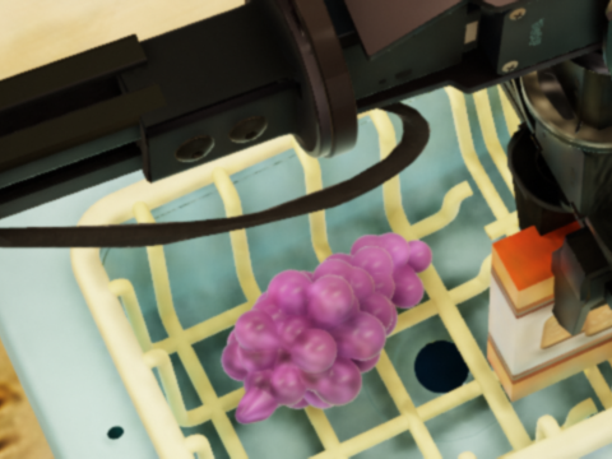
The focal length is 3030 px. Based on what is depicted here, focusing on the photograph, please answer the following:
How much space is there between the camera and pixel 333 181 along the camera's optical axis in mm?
895

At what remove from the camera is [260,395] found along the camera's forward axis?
2.814 ft

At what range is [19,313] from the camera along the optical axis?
851 mm

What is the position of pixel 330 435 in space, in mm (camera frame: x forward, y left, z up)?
(877, -7, -60)

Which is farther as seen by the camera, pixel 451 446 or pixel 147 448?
pixel 451 446

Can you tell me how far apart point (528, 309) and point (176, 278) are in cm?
12.9

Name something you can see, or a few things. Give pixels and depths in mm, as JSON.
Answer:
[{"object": "purple grapes", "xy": [311, 349], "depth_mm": 850}]

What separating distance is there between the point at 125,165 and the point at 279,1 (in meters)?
0.049

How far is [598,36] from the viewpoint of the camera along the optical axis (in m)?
0.678

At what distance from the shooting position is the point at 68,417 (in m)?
0.836

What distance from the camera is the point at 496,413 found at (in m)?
0.879

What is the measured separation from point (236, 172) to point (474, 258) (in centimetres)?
8.6

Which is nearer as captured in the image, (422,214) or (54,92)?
(54,92)

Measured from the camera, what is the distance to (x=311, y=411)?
2.891 ft

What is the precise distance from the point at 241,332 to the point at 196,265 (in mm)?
49

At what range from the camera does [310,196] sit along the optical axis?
2.316 feet

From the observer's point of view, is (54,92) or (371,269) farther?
(371,269)

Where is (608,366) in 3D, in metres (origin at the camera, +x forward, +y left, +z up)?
(0.894, -0.089, -0.040)
